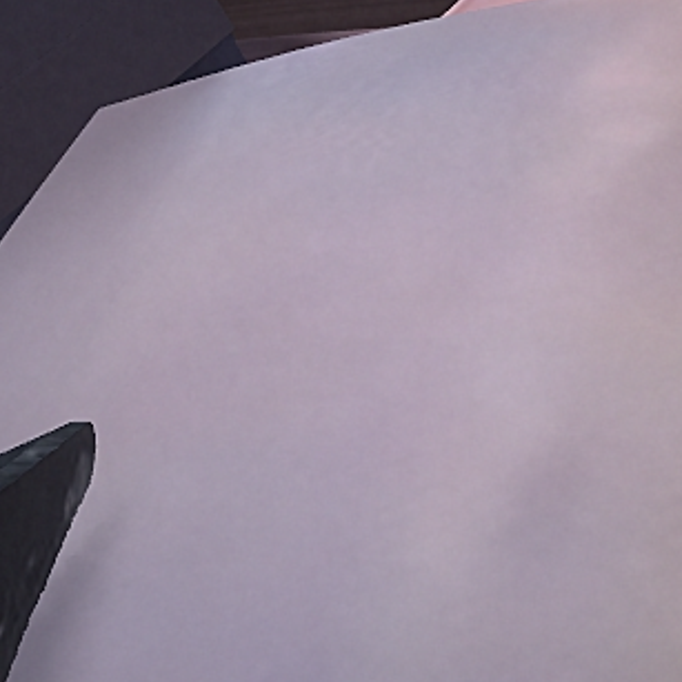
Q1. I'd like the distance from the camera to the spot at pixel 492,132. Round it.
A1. 17 cm

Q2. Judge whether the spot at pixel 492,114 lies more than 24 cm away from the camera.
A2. No

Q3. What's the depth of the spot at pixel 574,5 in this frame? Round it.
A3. 18 cm

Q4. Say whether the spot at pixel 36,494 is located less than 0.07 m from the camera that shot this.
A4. No

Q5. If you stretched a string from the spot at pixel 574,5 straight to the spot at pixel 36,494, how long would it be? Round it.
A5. 13 cm

